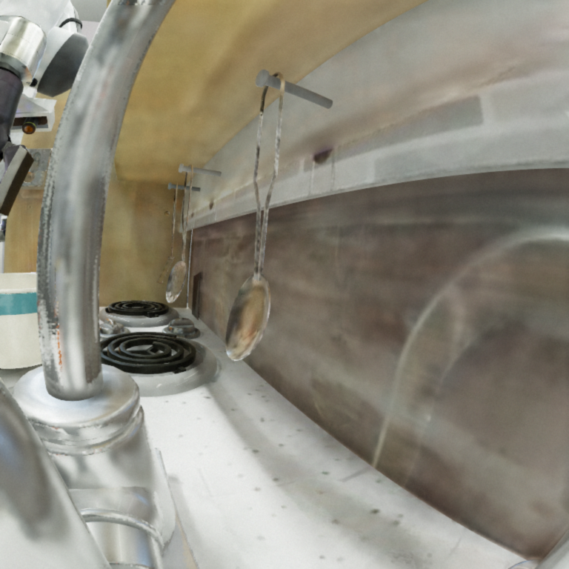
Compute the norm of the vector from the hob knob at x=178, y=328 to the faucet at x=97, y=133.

My estimate is 324 millimetres.

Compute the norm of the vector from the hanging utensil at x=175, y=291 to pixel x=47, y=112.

My estimate is 263 millimetres.

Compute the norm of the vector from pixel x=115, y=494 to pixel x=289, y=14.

My estimate is 195 millimetres.

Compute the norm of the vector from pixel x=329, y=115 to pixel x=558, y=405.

My estimate is 171 millimetres.

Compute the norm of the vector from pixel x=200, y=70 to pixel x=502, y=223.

My estimate is 196 millimetres.

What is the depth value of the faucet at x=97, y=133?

Around 44 millimetres.

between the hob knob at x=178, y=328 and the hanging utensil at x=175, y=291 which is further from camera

It's the hob knob.

